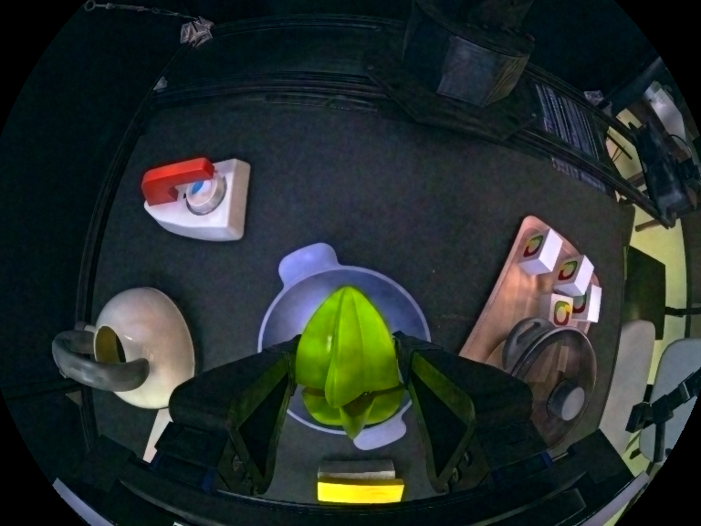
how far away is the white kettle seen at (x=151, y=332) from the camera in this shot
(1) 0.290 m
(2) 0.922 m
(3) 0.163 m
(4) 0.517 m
(3)
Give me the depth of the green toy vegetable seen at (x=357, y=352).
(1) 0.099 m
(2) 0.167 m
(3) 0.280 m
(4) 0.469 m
(1)
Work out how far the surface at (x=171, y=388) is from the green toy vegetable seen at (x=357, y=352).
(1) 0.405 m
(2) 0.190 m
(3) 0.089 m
(2)
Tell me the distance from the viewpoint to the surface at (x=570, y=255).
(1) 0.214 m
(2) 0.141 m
(1)
